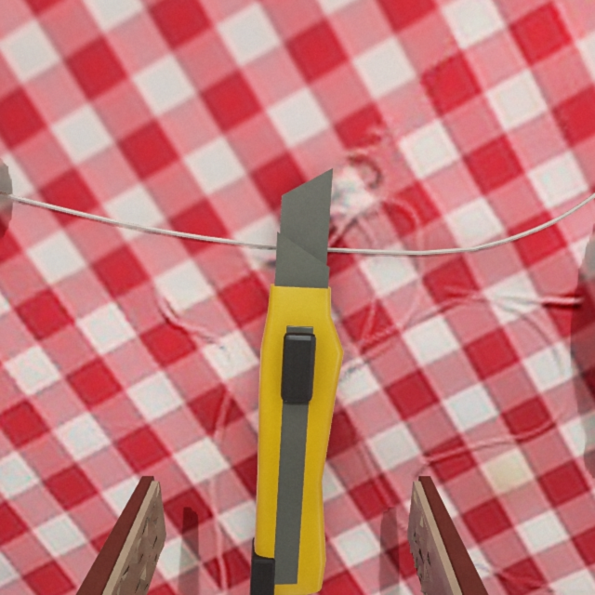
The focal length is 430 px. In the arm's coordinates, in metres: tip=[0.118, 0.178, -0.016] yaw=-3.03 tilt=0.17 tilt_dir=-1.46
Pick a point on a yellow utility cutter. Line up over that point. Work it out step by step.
Yellow utility cutter: pixel (301, 261)
Going straight down, the gripper lands at: (288, 455)
Offset right in the image ≈ 0.005 m
Offset up in the image ≈ 0.074 m
Image right, in the arm's axes = (cos(yaw), sin(yaw)) = (cos(-3.03), sin(-3.03)) = (-0.994, -0.111)
Image up, in the arm's axes = (-sin(yaw), cos(yaw)) = (0.111, -0.994)
Move = offset right · image right + offset up · image up = 0.005 · (-0.994, -0.111) + 0.074 · (0.111, -0.994) = (0.003, -0.074) m
Goal = tip + move = (0.118, 0.178) + (0.003, -0.074) = (0.121, 0.104) m
Length of the move = √(0.003² + (-0.074)²) = 0.074 m
Lined up before the move (within 0.02 m)? 0.074 ≥ 0.02, so no
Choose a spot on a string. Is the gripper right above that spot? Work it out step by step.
String: pixel (418, 253)
Going straight down, the gripper lands at: (288, 455)
Offset right in the image ≈ 0.051 m
Offset up in the image ≈ 0.076 m
Image right, in the arm's axes = (cos(yaw), sin(yaw)) = (cos(-3.03), sin(-3.03)) = (-0.994, -0.111)
Image up, in the arm's axes = (-sin(yaw), cos(yaw)) = (0.111, -0.994)
Move = offset right · image right + offset up · image up = 0.051 · (-0.994, -0.111) + 0.076 · (0.111, -0.994) = (-0.042, -0.081) m
Goal = tip + move = (0.118, 0.178) + (-0.042, -0.081) = (0.076, 0.097) m
Length of the move = √((-0.042)² + (-0.081)²) = 0.091 m
Lined up (within 0.02 m)? 0.091 ≥ 0.02, so no
